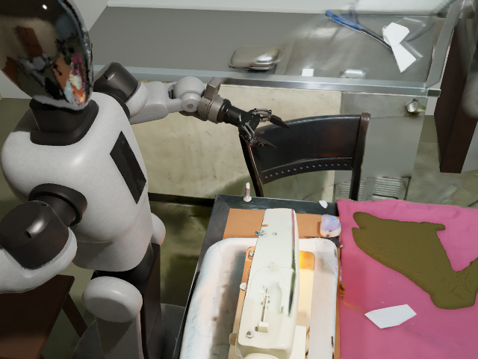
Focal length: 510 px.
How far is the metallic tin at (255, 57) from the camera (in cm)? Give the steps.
Real span ≈ 19.2 cm
Edges: (231, 57), (278, 57)
Apparent span = 278 - 231 = 47 px
Distance from the camera = focal length * real span / apparent span = 510 * 19.2 / 47 = 208.3 cm
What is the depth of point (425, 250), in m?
1.399
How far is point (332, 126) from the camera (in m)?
1.710
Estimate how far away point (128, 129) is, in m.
1.070
